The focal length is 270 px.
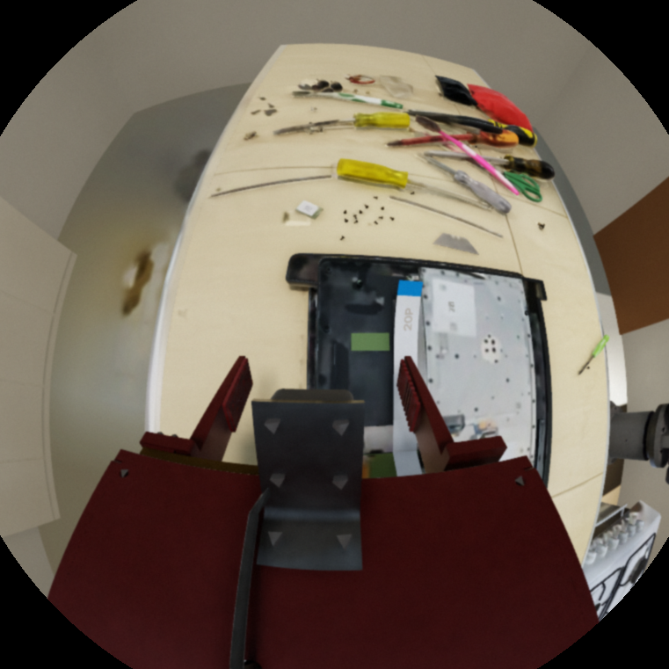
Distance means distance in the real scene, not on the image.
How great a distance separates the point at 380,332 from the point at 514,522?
173 millimetres

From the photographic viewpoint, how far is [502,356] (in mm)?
211

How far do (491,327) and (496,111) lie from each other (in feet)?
1.543

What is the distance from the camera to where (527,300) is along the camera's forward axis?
0.230 metres

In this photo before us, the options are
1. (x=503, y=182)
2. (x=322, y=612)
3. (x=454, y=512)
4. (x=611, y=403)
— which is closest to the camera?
(x=322, y=612)

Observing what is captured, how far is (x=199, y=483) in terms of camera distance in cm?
7.1

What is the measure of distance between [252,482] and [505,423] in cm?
21.9

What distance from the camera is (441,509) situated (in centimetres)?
6.4

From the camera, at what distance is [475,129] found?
0.923ft

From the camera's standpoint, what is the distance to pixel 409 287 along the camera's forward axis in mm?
199

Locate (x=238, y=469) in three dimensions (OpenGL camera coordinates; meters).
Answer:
(-0.034, -0.047, -0.082)

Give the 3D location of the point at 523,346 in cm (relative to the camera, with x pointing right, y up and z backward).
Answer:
(18.2, -1.2, -21.4)

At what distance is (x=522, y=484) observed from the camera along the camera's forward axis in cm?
6.6

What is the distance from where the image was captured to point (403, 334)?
0.672ft

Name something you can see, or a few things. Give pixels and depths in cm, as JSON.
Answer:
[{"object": "grey handled screwdriver", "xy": [498, 199], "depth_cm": 26.6}, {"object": "yellow screwdriver", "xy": [376, 174], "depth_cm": 26.1}, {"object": "pink toothbrush", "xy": [431, 123], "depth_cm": 27.4}, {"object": "black brown screwdriver", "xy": [534, 170], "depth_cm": 28.3}, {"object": "red handled screwdriver", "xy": [472, 139], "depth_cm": 29.9}]

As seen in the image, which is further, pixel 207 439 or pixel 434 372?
pixel 434 372

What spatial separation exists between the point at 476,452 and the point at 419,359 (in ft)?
0.418

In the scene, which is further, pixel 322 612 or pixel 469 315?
pixel 469 315
